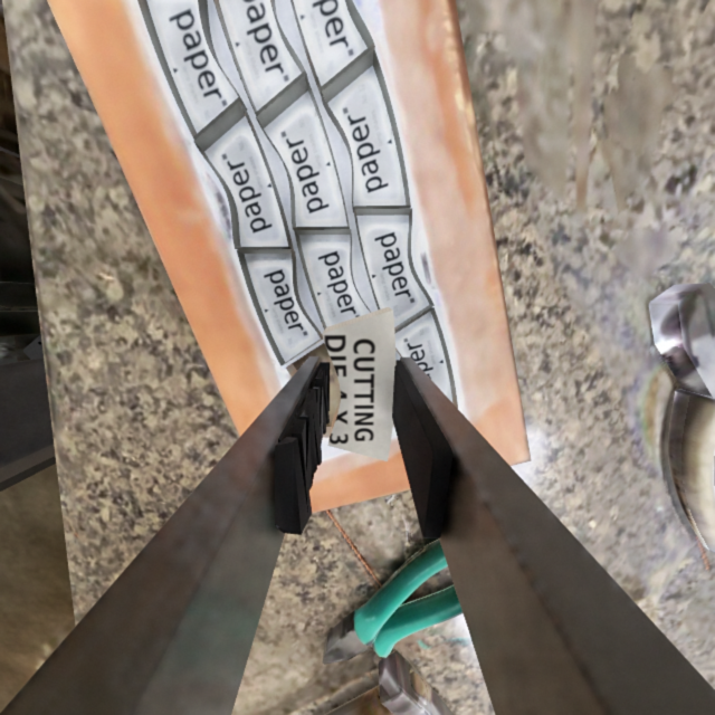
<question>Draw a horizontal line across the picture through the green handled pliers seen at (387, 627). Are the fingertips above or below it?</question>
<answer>above</answer>
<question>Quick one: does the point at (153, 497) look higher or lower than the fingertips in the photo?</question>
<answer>lower</answer>
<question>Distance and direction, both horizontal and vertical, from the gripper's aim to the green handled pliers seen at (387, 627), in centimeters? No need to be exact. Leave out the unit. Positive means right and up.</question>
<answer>(2, -20)</answer>
